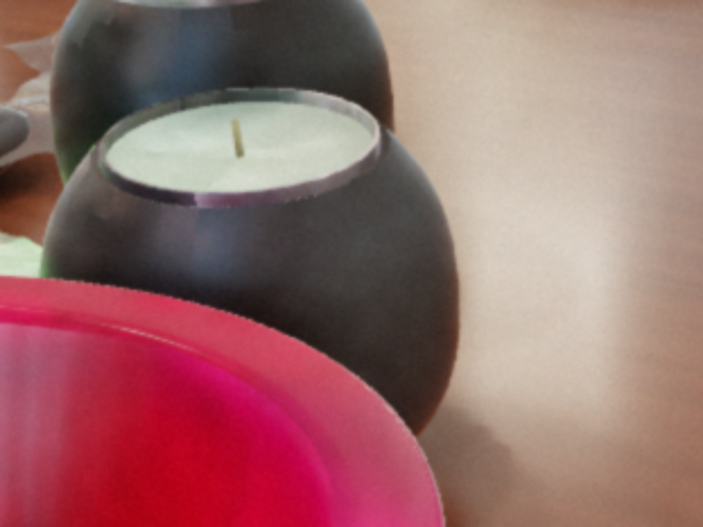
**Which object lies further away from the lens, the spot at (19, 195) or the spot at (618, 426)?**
spot at (19, 195)

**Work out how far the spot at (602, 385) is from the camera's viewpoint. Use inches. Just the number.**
13.5

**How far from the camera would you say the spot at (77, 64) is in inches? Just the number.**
14.3

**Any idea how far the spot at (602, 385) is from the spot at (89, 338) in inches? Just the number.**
4.2

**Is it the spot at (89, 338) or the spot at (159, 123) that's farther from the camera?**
spot at (159, 123)

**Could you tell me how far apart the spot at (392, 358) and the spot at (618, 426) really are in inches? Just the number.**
2.1

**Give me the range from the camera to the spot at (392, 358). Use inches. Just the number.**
11.6

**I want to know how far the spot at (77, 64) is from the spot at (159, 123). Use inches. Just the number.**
2.0

